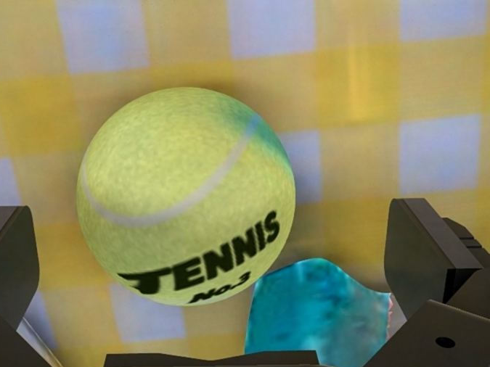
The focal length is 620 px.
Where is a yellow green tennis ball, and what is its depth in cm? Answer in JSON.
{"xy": [181, 236], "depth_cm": 15.7}
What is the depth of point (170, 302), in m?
0.176
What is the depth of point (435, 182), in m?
0.222
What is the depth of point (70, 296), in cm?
23.9
